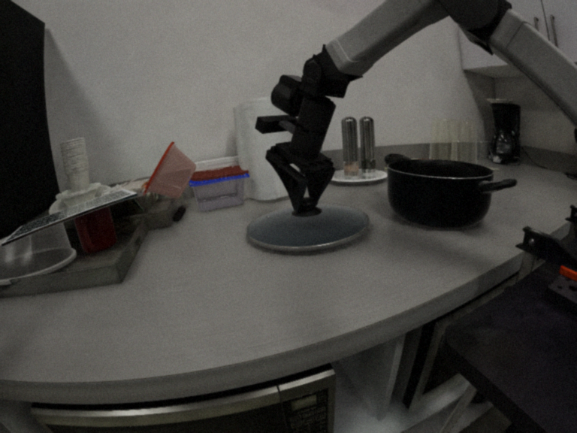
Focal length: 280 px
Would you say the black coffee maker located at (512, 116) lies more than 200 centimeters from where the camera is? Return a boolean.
False
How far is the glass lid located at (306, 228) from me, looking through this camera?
~48.5 centimeters.
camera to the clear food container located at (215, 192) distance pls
~73.3 centimeters.
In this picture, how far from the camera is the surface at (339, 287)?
~35.5 centimeters.
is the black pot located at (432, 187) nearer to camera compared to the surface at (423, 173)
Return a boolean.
True
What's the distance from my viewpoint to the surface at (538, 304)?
~19.0 centimeters.
